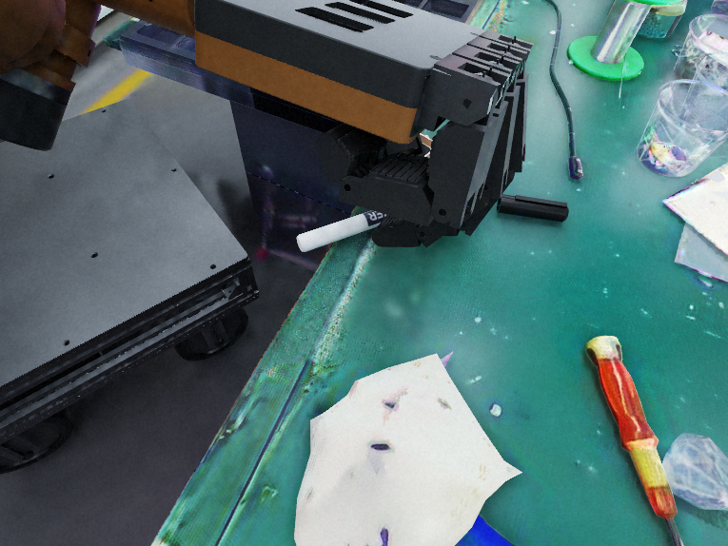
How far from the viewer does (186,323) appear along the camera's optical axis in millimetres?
832

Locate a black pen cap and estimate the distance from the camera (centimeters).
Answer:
(518, 209), 35.5 centimeters

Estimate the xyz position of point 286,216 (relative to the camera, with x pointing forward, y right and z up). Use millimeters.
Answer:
(1145, -188, 138)

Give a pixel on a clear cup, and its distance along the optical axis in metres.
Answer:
[675,149], 0.373 metres

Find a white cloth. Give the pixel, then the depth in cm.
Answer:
(373, 470), 23.5 cm

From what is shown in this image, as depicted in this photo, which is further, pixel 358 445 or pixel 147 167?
pixel 147 167

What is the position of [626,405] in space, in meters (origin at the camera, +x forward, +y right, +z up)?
(0.266, 0.148, -0.075)

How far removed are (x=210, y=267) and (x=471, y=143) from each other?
26.06 inches

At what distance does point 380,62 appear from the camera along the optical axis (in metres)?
0.196

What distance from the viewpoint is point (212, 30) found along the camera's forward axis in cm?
21.9

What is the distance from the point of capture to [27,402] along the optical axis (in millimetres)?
743

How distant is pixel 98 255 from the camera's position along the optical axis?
79.4 centimetres

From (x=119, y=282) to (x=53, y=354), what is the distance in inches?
5.55

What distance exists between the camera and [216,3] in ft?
0.693

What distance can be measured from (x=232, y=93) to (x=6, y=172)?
20.16 inches

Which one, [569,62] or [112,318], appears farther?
[112,318]

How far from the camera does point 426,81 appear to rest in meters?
0.196

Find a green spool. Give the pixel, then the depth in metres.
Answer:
(616,36), 0.462 metres

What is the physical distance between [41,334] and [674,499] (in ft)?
2.609

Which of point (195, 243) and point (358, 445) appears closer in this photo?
point (358, 445)

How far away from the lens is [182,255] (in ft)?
2.628
